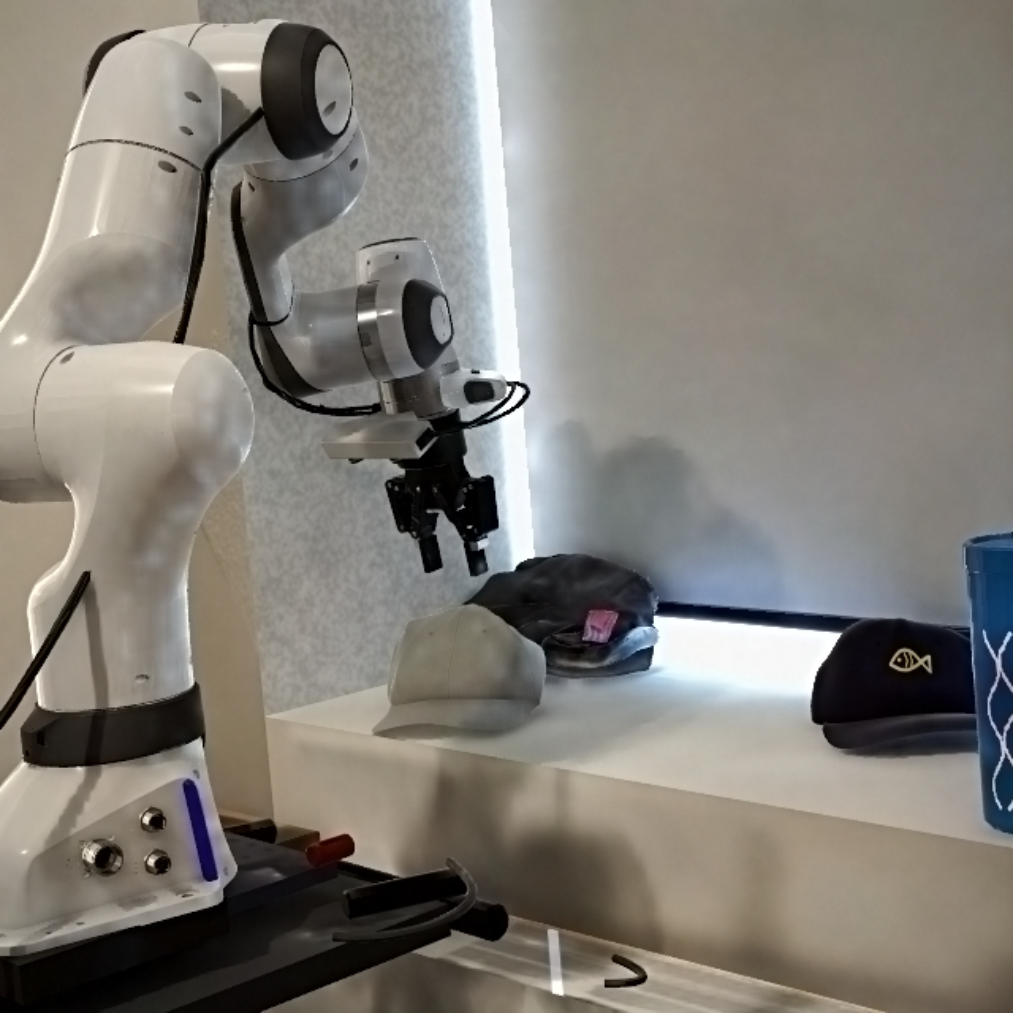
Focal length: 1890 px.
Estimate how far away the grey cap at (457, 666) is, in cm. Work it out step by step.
Real size ≈ 16.6 cm
Endpoints: (391, 667), (546, 665)
Apparent size = √((546 − 391)² + (667 − 665)²) = 155 px
Distance = focal length × real size / apparent size = 1890 × 16.6 / 155 = 202.4 cm
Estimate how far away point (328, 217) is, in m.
1.654
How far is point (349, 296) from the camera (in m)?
1.814
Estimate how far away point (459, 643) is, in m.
1.942
